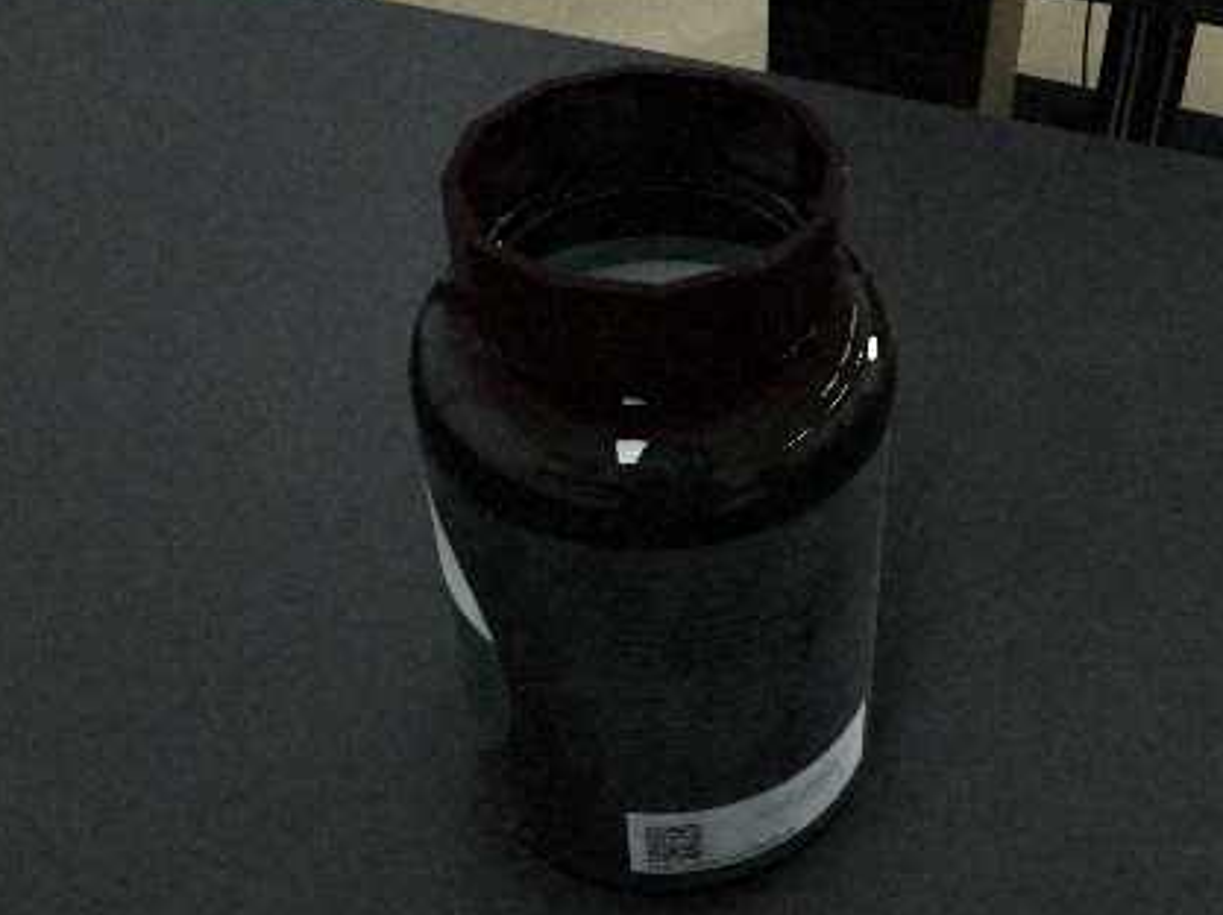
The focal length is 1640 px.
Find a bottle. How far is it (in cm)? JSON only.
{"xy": [661, 417], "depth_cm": 19.2}
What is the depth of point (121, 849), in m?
0.26
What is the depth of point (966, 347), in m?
0.35
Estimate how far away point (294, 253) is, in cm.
36.8
